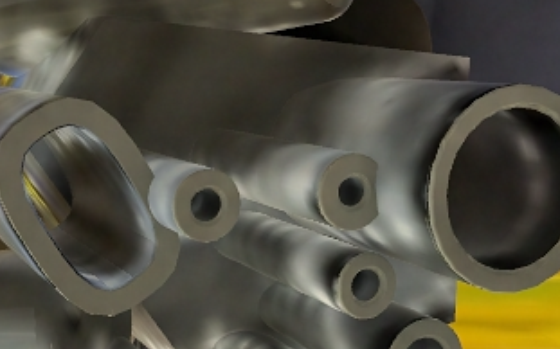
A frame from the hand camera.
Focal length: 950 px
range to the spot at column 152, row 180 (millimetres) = 80
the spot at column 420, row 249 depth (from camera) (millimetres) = 74
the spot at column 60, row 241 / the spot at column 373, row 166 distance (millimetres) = 38
